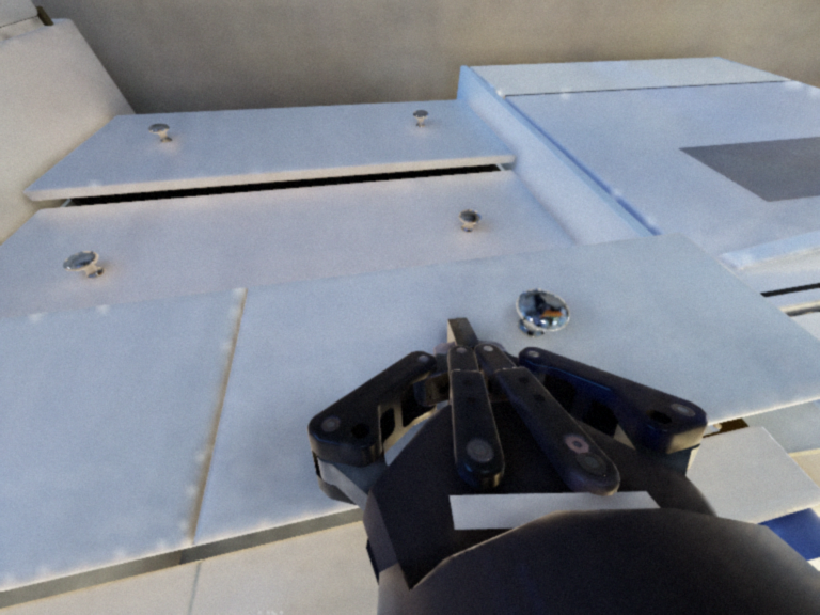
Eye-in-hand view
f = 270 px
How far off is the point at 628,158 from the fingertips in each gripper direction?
Right by 29.3 cm, up by 13.7 cm and forward by 29.0 cm.
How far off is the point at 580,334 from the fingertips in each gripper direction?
Right by 8.3 cm, down by 0.6 cm and forward by 0.7 cm.
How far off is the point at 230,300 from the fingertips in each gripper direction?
Left by 15.6 cm, up by 1.1 cm and forward by 3.2 cm.
